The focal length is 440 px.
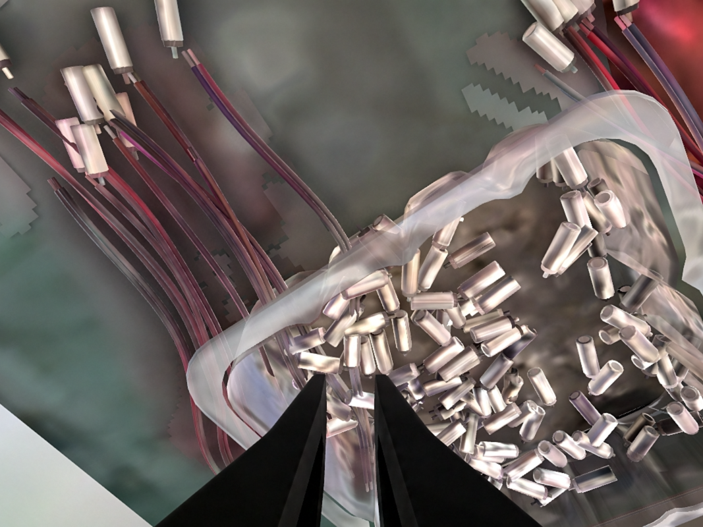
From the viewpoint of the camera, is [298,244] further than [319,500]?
Yes

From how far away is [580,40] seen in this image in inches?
4.22

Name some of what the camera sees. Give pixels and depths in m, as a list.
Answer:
- small silver cylinder (348, 347): 0.131 m

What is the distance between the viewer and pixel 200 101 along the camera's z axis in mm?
118

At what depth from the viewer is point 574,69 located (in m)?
0.110

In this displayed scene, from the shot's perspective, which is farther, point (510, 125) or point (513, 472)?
point (513, 472)

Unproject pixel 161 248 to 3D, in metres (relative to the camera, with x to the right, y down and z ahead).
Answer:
(-0.054, -0.004, 0.126)

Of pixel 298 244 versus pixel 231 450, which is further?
pixel 231 450

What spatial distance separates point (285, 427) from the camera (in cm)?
8.0

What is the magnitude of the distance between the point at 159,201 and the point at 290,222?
0.127 ft

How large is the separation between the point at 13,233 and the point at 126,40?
0.228 ft

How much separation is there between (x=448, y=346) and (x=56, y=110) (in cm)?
13.1

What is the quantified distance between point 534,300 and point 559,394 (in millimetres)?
43

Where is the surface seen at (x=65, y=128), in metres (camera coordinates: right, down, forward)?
(-0.072, -0.034, 0.112)

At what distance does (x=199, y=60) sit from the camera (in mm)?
114

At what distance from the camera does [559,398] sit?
0.520 feet

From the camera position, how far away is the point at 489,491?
6.0 cm

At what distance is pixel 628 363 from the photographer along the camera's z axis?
0.501ft
